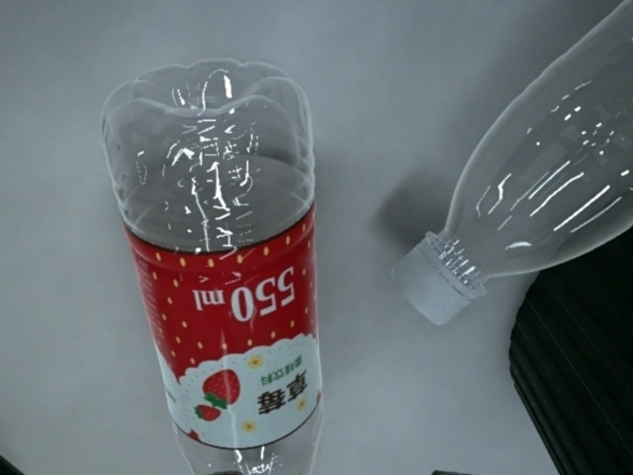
How far in front of the tool tip does the clear plastic bottle at (235, 330) sit along the approach axis, ignoring sideways offset? (Unit: mm) Just the number.
Answer:
78
Would lining up on the clear plastic bottle at (235, 330) mean heading right? (yes/no)
Answer:
No.
How far is point (290, 273) in front of your fingers, counting only the direction they point? (Unit: mm) Just the number.
Answer:
86
Say the move that gets the fingers lined up with point (97, 11). (Unit: mm)
Answer:
left: 70 / up: 65
How much lateral travel brings the tool tip in line with point (290, 273)? (Unit: mm)
Answer:
left: 9
